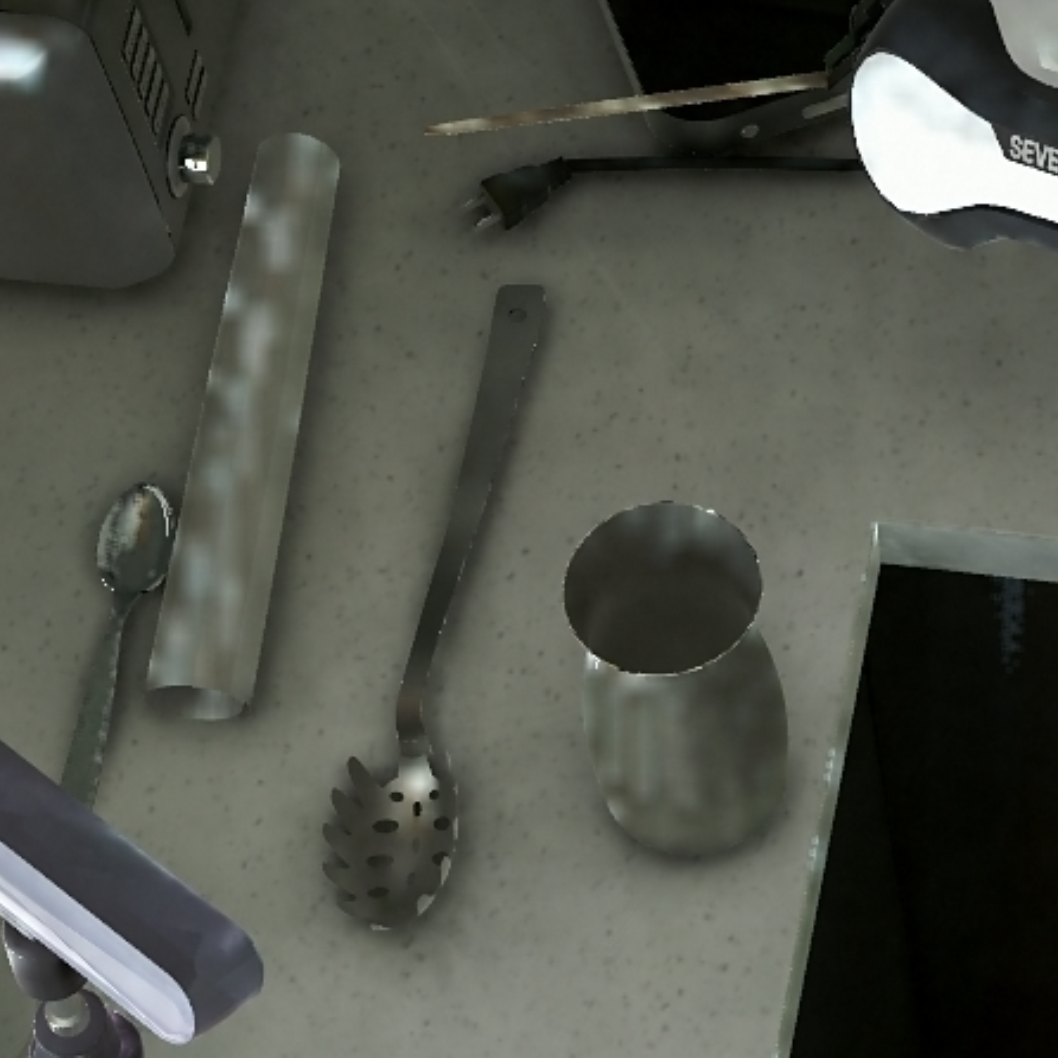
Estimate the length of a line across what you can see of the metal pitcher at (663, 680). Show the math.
Actual size ~ 8.0 cm
Edges: (581, 695), (773, 661)
Apparent size = sqrt((773 - 581)**2 + (695 - 661)**2) = 195 px
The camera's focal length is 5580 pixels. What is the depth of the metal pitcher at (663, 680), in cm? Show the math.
Distance = focal length * actual size / apparent size = 5580 * 8.0 / 195 = 228.9 cm
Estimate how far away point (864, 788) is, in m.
2.618
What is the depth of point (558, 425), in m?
2.480
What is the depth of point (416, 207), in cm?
255.1
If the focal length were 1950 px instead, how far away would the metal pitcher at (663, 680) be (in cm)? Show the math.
Distance = focal length * actual size / apparent size = 1950 * 8.0 / 195 = 80.0 cm
